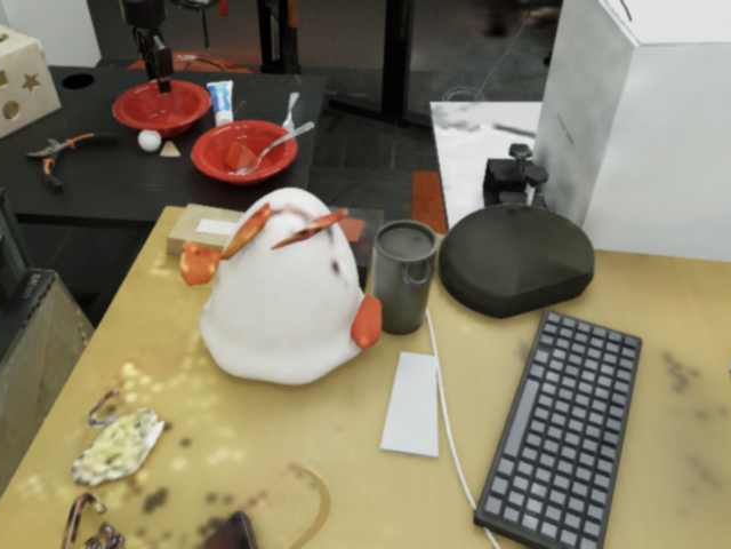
**What's the distance from my viewpoint to the computer keyboard at (557,438)?**
75.6 centimetres

**distance from camera to the dark cup at (392,283)?**
82.1 centimetres

**Between the computer keyboard at (557,438) and the dark cup at (392,283), what's the distance?**
25.5 centimetres

**Which is the far one, the surface at (22,376) or the orange red block at (242,158)?**
The orange red block at (242,158)

**If you stretched a string from the orange red block at (242,158) straight to the surface at (197,8), how long would it be?**
33.4 centimetres

**Is the surface at (535,215) more in the foreground than the surface at (94,507)? Yes or no?**
No

**Let me know the depth of the surface at (345,70).**
297.7 centimetres

